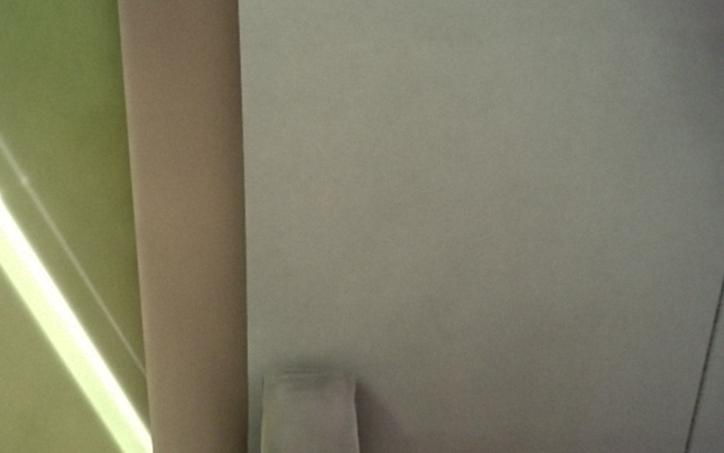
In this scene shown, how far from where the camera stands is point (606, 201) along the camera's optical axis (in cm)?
8.2

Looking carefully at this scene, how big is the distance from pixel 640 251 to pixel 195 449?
0.052m

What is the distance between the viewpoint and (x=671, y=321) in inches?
3.49

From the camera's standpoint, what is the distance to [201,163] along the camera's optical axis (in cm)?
9.3

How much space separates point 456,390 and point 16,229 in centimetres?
4.7

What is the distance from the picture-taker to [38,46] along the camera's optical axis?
0.297ft

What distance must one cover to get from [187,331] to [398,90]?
0.125ft

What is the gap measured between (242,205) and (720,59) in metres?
0.045

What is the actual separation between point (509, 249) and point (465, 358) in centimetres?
1.2

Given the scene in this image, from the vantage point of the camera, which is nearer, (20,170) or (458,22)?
(458,22)

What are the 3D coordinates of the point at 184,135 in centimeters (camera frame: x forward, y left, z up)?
(9.2, 1.7, 0.9)

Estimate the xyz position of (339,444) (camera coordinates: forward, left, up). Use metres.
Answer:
(0.082, 0.002, -0.019)

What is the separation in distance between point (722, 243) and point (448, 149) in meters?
0.026

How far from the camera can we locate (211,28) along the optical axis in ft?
0.292

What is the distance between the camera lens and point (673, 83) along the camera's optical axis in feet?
0.255

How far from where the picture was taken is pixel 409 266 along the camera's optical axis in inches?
3.28

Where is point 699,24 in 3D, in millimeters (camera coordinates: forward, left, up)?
(76, -26, 16)

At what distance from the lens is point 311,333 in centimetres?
8.5

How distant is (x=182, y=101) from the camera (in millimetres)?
91
